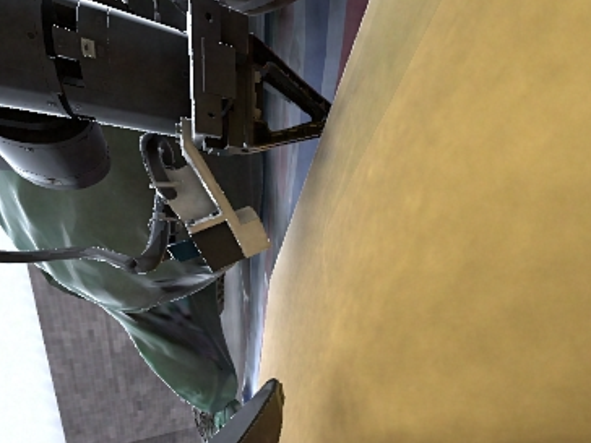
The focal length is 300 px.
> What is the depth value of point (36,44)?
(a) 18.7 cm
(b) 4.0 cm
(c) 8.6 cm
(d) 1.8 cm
(a) 18.7 cm
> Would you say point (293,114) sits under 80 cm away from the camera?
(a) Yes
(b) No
(a) Yes
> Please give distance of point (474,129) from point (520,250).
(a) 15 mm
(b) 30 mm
(b) 30 mm
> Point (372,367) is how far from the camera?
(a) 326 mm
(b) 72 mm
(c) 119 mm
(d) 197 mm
(b) 72 mm
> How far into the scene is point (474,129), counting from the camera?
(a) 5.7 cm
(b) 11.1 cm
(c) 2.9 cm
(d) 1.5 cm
(a) 5.7 cm
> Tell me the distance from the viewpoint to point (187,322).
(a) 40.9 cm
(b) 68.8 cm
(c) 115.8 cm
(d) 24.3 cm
(b) 68.8 cm
